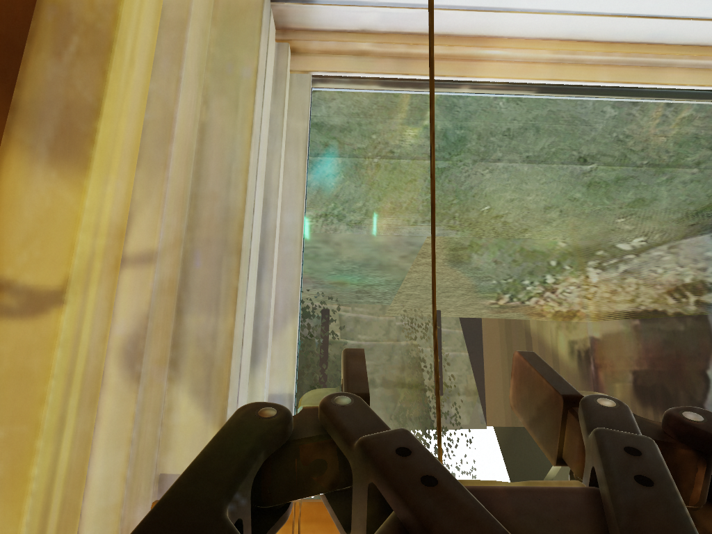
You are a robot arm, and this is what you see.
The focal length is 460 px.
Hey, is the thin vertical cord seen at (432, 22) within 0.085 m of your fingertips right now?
no
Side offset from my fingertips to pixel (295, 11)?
left 0.063 m
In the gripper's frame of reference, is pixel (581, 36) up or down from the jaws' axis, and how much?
up 0.167 m
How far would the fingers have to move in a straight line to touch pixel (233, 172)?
0.162 m
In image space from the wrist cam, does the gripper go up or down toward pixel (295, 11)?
up
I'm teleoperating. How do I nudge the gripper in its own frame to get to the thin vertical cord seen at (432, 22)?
right 0.004 m, then up 0.129 m, then forward 0.047 m
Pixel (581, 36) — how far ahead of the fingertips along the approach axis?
0.204 m
